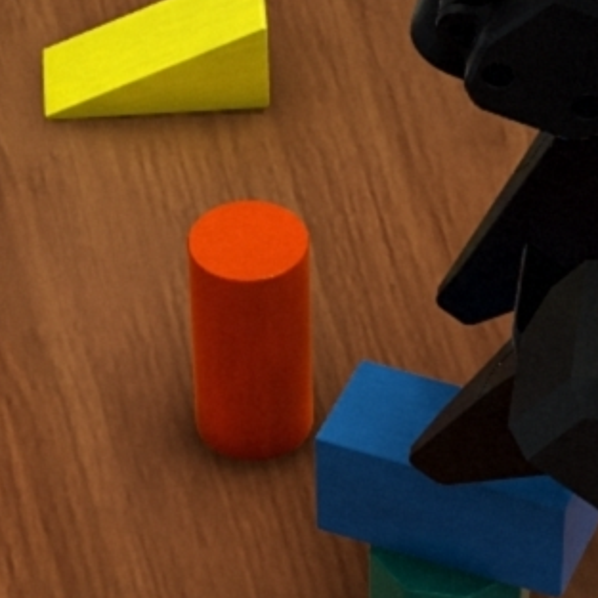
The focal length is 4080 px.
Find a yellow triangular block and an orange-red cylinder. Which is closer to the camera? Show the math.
Yellow triangular block: at (169, 62), depth: about 108.5 cm
Orange-red cylinder: at (247, 344), depth: about 97.4 cm
Compare the depths: 97.4 < 108.5
Answer: orange-red cylinder
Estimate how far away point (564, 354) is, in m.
0.776
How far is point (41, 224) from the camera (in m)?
1.066
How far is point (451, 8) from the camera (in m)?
0.780
